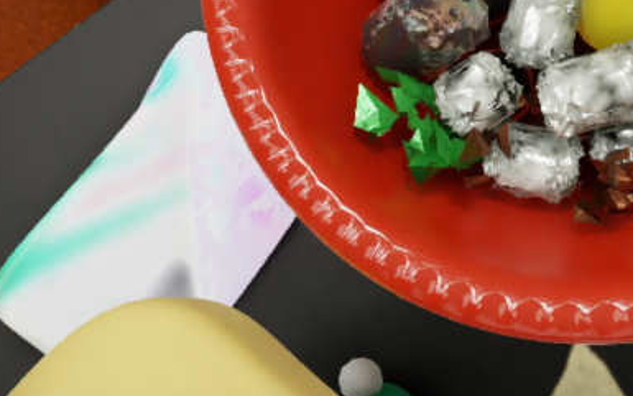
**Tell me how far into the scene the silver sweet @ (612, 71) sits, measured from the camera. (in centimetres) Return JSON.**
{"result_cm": 22.3}

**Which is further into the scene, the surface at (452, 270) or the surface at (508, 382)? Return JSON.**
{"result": "surface at (508, 382)"}

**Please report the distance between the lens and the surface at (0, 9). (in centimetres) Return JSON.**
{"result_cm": 133.5}

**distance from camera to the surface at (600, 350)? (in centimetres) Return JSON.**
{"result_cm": 39.5}

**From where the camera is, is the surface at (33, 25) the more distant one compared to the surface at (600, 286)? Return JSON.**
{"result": true}

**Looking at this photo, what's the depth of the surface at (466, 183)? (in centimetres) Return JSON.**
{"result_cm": 24.2}

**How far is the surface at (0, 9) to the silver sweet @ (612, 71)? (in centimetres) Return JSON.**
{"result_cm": 123.6}

